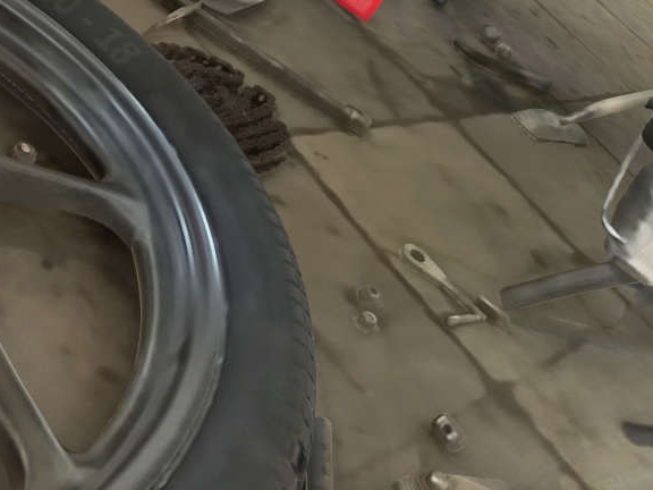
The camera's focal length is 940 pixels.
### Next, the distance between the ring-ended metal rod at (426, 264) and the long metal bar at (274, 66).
Approx. 0.241 m

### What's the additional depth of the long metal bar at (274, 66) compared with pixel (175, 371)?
Approx. 0.400 m

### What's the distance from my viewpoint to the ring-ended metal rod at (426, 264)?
Approx. 0.781 m

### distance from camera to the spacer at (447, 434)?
Approx. 0.634 m

